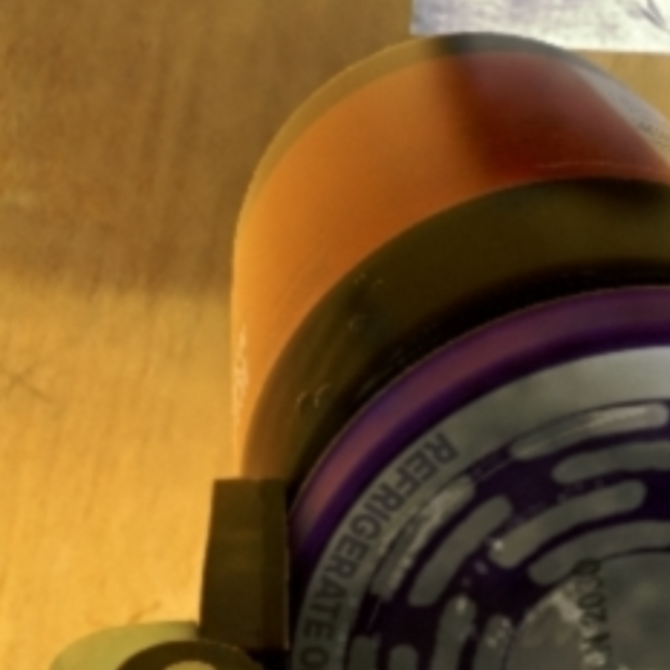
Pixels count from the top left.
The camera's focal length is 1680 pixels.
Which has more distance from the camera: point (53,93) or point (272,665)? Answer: Point (53,93).
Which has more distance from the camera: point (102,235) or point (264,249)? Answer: Point (102,235).
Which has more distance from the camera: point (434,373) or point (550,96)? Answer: Point (550,96).
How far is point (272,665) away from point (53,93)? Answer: 0.244 m.
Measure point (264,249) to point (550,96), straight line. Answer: 0.039 m.
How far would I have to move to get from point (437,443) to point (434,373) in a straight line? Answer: 0.007 m.
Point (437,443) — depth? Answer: 0.138 m.
